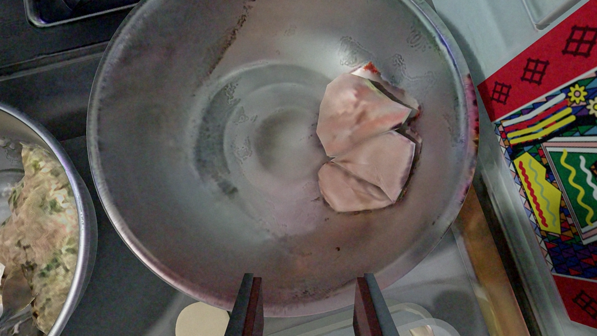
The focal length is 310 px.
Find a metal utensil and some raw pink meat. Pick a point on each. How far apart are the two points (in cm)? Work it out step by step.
Metal utensil: pixel (11, 288), depth ≈ 28.8 cm
Raw pink meat: pixel (350, 194), depth ≈ 31.7 cm
Gap across the image ≈ 32.9 cm
Depth gap = 31.7 − 28.8 = 2.9 cm
Total distance = √(gap across the image² + depth gap²) = √(32.9² + 2.9²) = 33.0 cm
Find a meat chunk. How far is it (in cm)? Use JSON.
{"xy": [337, 129], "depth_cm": 30.8}
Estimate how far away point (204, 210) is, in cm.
31.0
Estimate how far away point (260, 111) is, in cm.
35.3
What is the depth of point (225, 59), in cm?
33.9
